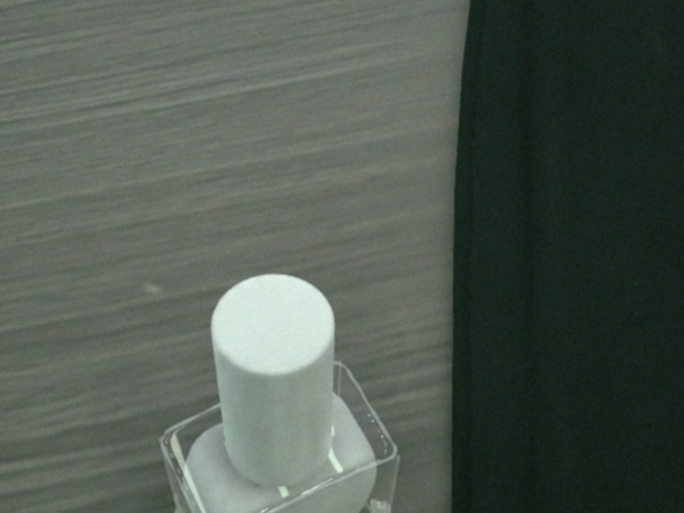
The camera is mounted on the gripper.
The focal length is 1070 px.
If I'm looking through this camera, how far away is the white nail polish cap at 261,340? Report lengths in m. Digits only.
0.135

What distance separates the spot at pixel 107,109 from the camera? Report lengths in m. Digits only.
0.251

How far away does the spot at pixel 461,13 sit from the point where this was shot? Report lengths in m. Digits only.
0.275

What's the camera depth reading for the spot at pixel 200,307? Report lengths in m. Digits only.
0.215

